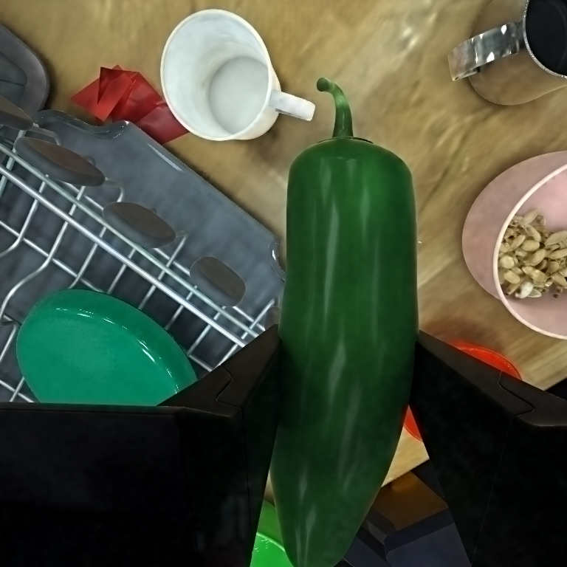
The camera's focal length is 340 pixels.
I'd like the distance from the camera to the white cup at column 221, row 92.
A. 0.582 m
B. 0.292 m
B. 0.292 m
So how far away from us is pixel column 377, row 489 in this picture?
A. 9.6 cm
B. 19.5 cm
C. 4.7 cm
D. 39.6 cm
A. 9.6 cm
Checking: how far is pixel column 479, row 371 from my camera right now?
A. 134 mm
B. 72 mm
B. 72 mm
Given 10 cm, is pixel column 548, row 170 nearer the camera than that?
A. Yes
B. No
B. No
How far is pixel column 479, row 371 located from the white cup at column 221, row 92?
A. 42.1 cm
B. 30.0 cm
B. 30.0 cm
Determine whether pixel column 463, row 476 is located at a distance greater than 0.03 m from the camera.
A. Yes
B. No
A. Yes
